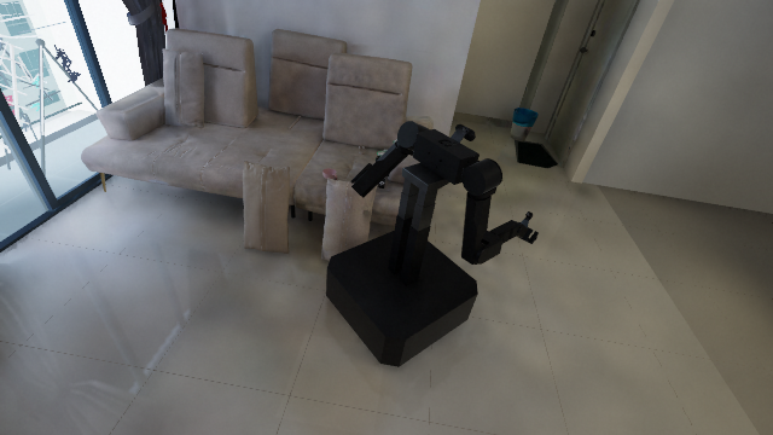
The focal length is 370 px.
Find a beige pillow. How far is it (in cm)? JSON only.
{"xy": [271, 197], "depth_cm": 211.9}
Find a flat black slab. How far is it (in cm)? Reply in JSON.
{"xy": [521, 161], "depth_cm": 364.8}
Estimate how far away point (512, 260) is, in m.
2.44
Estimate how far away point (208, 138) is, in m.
2.56
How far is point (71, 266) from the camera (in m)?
1.98
